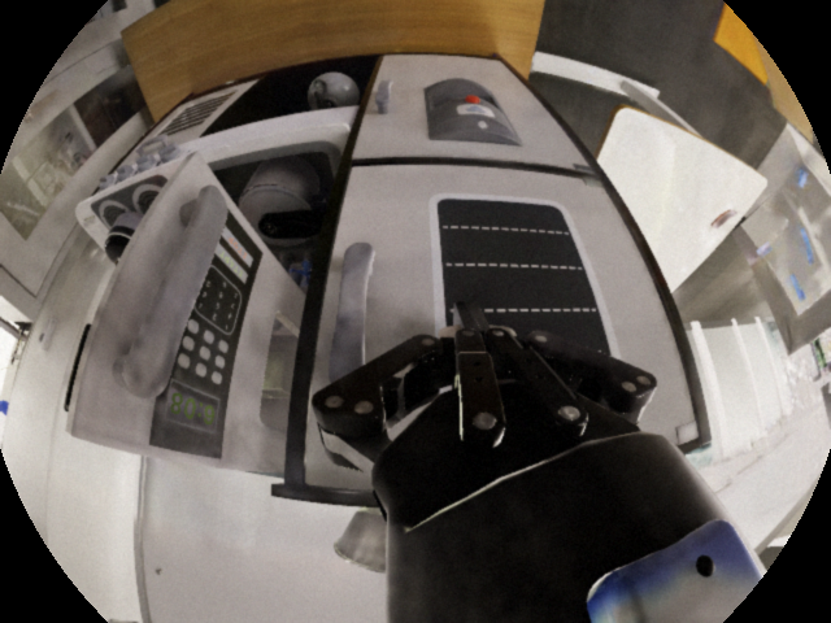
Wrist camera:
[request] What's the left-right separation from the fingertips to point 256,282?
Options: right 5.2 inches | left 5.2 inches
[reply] left 5.2 inches
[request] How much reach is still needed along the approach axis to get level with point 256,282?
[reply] 0.7 inches
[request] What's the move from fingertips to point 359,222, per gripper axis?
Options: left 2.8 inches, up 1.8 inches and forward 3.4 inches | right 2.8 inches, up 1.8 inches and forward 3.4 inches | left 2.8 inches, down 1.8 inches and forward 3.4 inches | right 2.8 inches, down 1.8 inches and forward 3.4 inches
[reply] left 2.8 inches, up 1.8 inches and forward 3.4 inches
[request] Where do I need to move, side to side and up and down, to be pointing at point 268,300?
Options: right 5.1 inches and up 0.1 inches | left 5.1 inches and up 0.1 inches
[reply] left 5.1 inches and up 0.1 inches
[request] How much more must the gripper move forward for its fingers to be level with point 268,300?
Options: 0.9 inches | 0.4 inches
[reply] 0.9 inches
